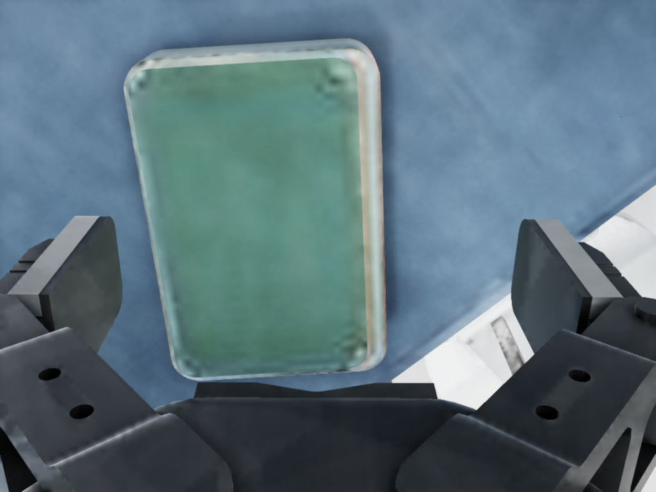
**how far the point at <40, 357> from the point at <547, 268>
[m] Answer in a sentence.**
A string stretched from the point at <40, 357> to the point at <547, 268> would measure 0.088 m.

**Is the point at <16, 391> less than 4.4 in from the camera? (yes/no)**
yes

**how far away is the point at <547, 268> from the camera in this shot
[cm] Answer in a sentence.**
The estimated depth of the point at <547, 268> from the camera is 12.9 cm.

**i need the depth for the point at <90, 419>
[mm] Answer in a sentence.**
The z-distance from the camera to the point at <90, 419> is 73 mm.

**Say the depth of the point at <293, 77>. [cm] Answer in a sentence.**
The z-distance from the camera to the point at <293, 77> is 19.8 cm.

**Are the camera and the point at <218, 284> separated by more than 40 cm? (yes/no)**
no

